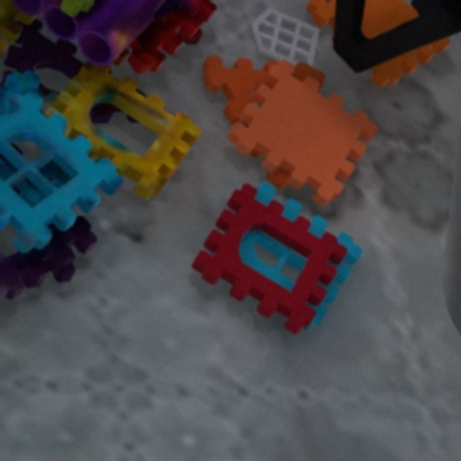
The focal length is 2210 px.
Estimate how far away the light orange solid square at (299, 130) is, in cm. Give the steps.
Real span ~ 4.6 cm
Opposite edges: (252, 99), (355, 167)
Span in pixels = sqrt((355 - 252)**2 + (167 - 99)**2) = 123 px
Depth = focal length * real span / span in pixels = 2210 * 4.6 / 123 = 82.7 cm
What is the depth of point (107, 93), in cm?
79.0
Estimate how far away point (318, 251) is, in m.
0.795
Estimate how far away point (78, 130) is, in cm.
76.9
